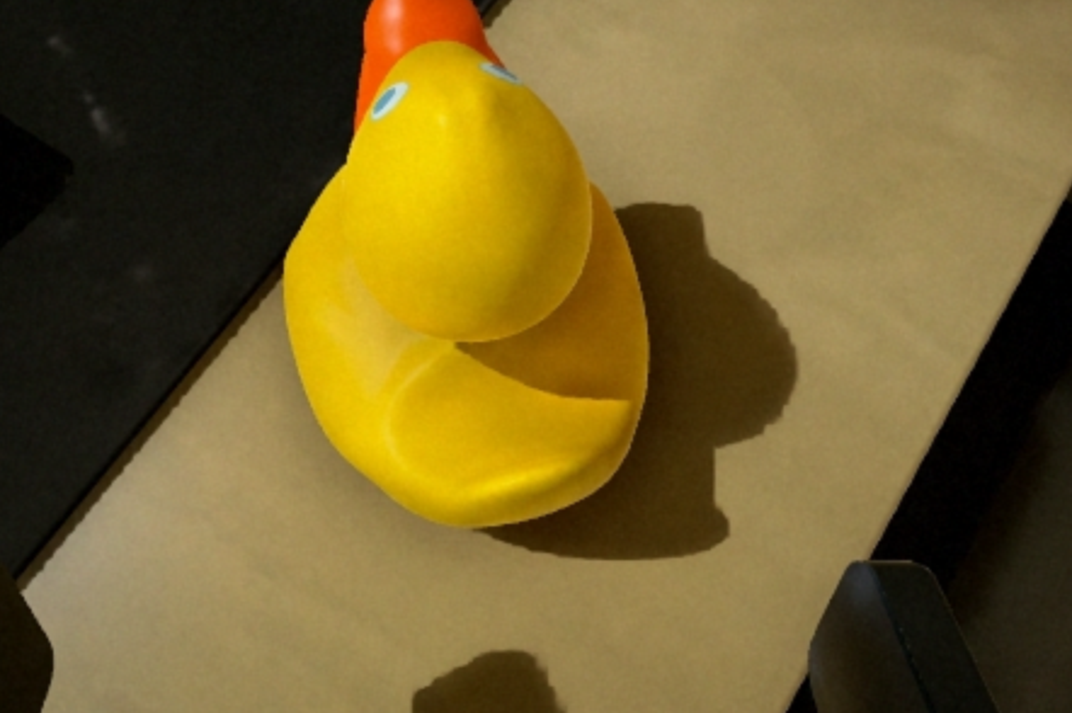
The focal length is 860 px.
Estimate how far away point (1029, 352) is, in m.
0.94
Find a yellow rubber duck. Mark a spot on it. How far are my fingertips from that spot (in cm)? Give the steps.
Where the fingertips would meet: pixel (434, 517), depth ~ 10.3 cm
Yellow rubber duck: pixel (396, 314), depth ~ 11.8 cm
Forward = object depth - fingertip depth = 11.8 - 10.3 = 1.5 cm
Right of the fingertips ~ -0.6 cm
Down from the fingertips ~ -2.5 cm
Distance = sqrt(forward**2 + right**2 + down**2) = sqrt(1.5**2 + (-0.6)**2 + (-2.5)**2) = 3.0 cm
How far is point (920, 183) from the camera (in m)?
0.17
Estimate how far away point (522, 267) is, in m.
0.11
